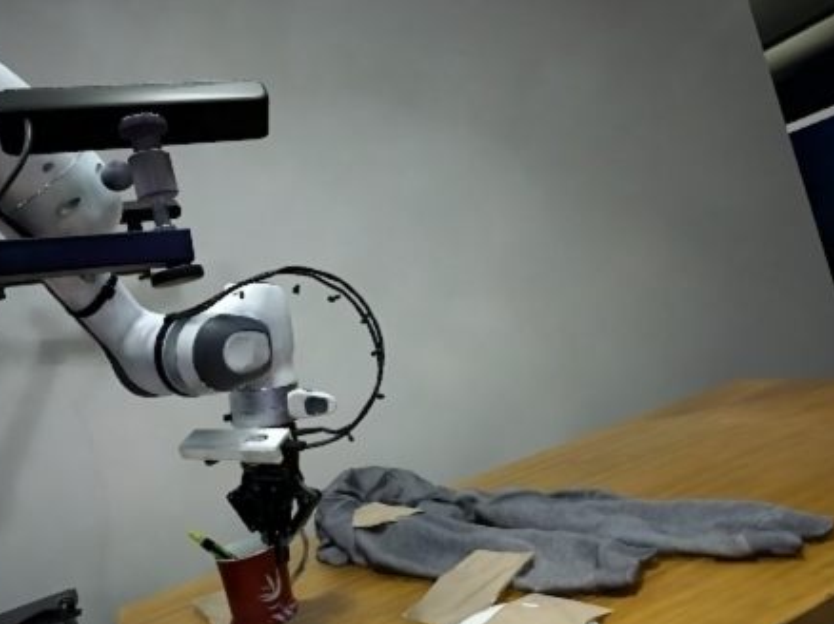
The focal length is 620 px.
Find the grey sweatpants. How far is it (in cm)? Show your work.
Position in the image: (558, 526)
Edge pixels: (314, 517), (757, 557)
Span in pixels = √((757 − 314)² + (557 − 517)²) = 445 px
Real span ≈ 64.5 cm
Depth = focal length × real span / span in pixels = 620 × 64.5 / 445 = 89.9 cm
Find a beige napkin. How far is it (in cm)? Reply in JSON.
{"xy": [469, 577], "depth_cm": 81.1}
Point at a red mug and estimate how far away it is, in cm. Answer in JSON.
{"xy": [250, 600], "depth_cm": 76.3}
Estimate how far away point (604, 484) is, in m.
1.08
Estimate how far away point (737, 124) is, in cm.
199.3
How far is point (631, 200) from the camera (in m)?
1.78
